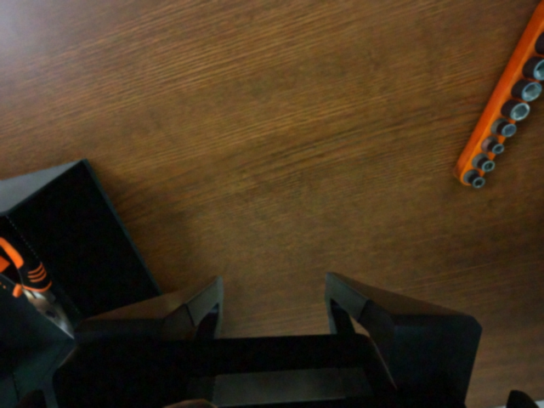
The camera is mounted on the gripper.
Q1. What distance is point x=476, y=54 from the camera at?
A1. Around 208 millimetres

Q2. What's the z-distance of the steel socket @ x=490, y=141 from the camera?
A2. Around 220 millimetres

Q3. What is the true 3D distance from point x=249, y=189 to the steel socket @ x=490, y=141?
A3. Around 175 millimetres

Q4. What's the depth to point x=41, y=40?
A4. Around 206 millimetres

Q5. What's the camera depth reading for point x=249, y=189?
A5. Around 257 millimetres

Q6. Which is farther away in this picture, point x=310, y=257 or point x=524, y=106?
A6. Point x=310, y=257

